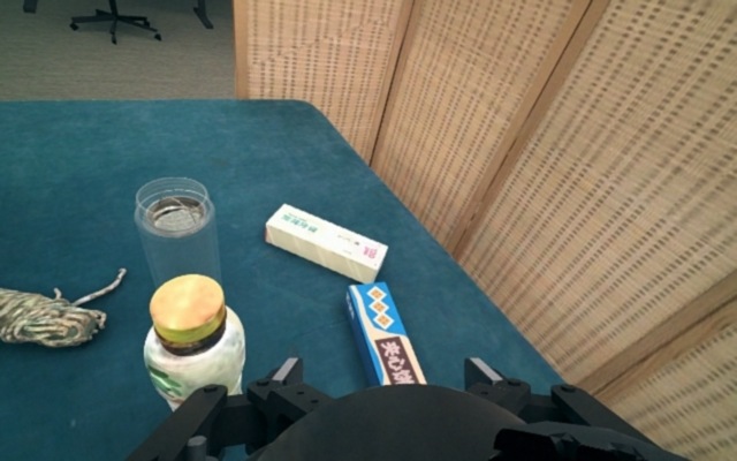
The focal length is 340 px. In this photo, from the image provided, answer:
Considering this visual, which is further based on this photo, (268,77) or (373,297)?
(268,77)

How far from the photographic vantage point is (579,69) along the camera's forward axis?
0.684 metres

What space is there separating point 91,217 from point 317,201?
0.351m

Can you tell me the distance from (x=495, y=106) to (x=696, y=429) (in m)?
0.766

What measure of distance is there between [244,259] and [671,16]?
784 millimetres

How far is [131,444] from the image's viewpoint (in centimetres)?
32.6

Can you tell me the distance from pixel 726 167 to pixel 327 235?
0.632m

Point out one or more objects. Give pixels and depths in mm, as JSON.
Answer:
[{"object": "clear jar", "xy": [180, 235], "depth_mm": 305}, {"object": "white toothpaste box", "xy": [359, 266], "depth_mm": 514}]

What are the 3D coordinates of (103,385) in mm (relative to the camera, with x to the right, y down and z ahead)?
(-277, 161, 357)

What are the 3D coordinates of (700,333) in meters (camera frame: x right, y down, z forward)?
(0.578, 0.179, 0.595)

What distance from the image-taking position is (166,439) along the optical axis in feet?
0.309

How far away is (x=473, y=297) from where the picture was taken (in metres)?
0.563

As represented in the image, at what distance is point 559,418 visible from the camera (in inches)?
4.95

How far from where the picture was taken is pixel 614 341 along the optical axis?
72.2 cm

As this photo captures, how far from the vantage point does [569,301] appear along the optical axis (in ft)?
2.594

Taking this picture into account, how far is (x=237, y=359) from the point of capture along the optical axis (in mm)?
241

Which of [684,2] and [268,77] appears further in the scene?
[268,77]

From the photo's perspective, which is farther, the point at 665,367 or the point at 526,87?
the point at 526,87
